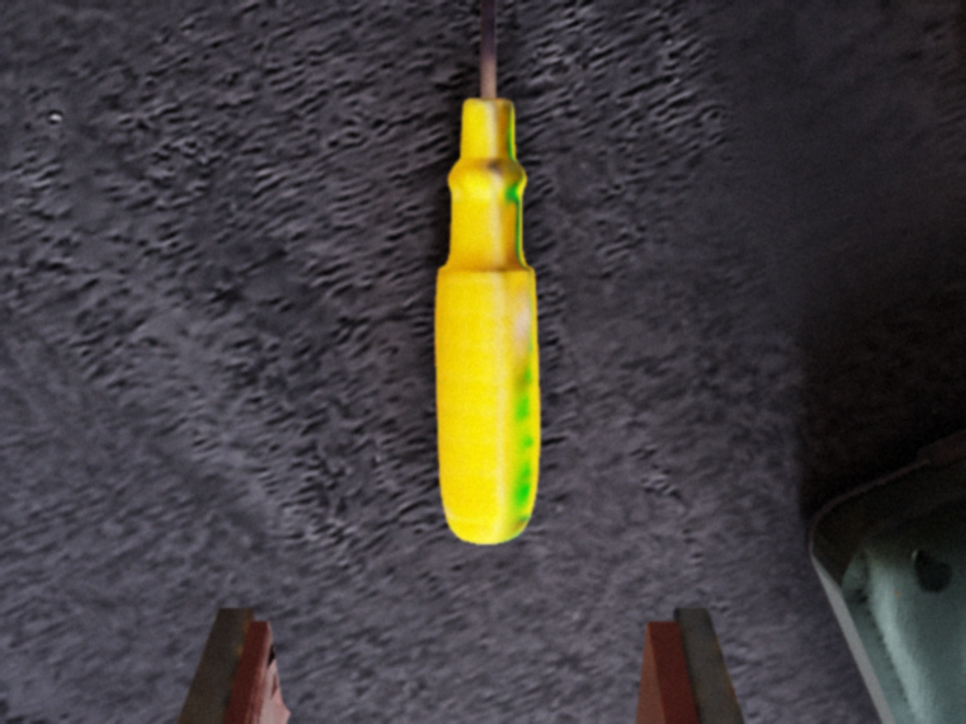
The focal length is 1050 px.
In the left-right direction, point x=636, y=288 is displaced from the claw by 2.8 cm to the right.
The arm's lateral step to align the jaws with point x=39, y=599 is 7.6 cm to the left.
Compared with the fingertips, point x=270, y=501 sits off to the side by 3.5 cm to the left.
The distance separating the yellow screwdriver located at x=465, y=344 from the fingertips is 6.1 cm.
